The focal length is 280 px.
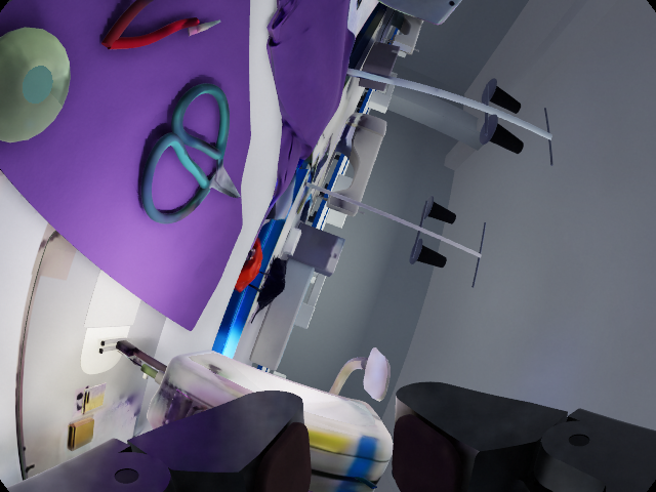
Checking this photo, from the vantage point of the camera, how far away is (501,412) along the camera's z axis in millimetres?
53

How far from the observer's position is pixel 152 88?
0.122 m

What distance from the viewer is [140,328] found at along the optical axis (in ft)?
0.670

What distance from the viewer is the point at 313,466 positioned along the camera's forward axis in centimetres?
12.5

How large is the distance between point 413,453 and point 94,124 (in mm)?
185

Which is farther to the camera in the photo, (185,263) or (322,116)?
(322,116)

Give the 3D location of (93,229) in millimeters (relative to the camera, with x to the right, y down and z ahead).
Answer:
(-134, -10, 119)

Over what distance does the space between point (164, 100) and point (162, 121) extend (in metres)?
0.016

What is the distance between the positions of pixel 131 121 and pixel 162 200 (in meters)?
0.074

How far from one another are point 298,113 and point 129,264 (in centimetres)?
31.4

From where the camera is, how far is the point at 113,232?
5.35 inches

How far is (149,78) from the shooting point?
115 mm

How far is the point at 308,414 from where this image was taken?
14.2cm

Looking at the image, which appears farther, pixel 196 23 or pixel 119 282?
pixel 119 282

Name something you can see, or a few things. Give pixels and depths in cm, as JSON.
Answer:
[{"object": "red thread snips", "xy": [161, 33], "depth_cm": 9.6}, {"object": "green handled scissors", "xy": [178, 140], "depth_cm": 15.8}, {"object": "white thread stand pole", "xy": [523, 123], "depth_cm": 61.2}, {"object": "purple fabric", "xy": [311, 80], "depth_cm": 34.4}]

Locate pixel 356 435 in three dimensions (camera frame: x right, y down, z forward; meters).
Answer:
(0.016, 0.110, 0.135)

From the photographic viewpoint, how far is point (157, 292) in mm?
211

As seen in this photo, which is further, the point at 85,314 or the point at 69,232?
the point at 85,314
